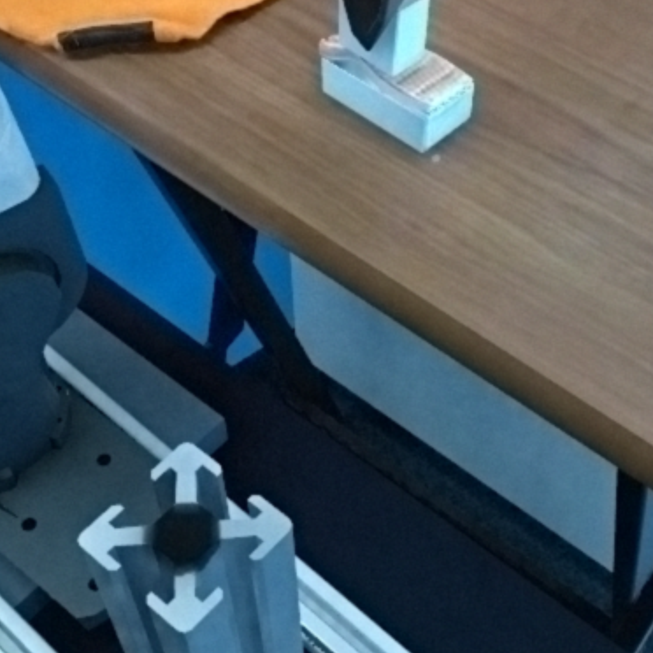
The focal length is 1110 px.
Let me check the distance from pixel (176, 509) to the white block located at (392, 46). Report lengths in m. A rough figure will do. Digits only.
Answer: 0.39
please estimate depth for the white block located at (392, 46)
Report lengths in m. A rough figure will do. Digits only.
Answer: 0.50
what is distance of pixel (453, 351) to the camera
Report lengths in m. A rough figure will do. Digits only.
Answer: 0.47
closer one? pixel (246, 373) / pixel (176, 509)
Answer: pixel (176, 509)
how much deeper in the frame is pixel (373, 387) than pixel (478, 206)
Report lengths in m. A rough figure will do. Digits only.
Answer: 0.79
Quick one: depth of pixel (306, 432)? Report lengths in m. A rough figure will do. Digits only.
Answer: 0.50
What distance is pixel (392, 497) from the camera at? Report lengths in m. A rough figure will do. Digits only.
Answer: 0.48
